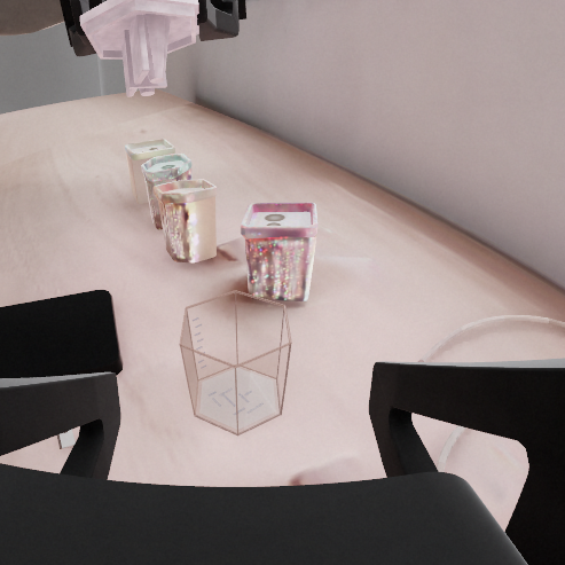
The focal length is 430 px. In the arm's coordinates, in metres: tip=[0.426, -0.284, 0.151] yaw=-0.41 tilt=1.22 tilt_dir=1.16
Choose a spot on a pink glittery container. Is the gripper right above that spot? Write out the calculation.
Pink glittery container: pixel (268, 267)
Spot straight below the gripper: (246, 514)
Offset right in the picture ~ 0.015 m
Offset up in the picture ~ 0.133 m
Picture right, in the arm's axes = (cos(yaw), sin(yaw)) = (cos(-0.41), sin(-0.41)) = (0.917, -0.399)
Picture up, in the arm's axes = (-sin(yaw), cos(yaw)) = (0.399, 0.917)
Move = offset right * picture right + offset up * picture up = 0.015 * (0.917, -0.399) + 0.133 * (0.399, 0.917) = (0.067, 0.116) m
Target = tip + move = (0.426, -0.284) + (0.067, 0.116) = (0.493, -0.168) m
Distance to move = sqrt(0.067**2 + 0.116**2) = 0.134 m
Lined up (within 0.02 m)? 0.134 >= 0.02, so no
